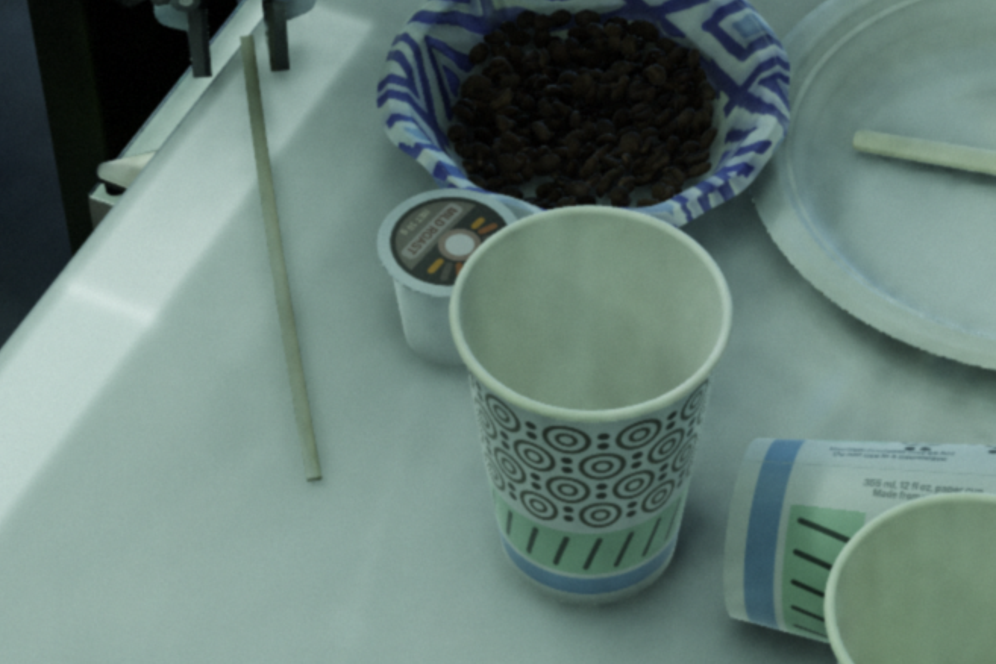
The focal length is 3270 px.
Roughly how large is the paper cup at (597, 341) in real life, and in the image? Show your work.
Real size ≈ 13.1 cm
Endpoints: (565, 207), (654, 580)
Apparent size = √((654 − 565)² + (580 − 207)²) = 383 px
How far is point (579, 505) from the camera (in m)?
1.039
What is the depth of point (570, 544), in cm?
105.9
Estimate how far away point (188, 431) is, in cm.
113.4
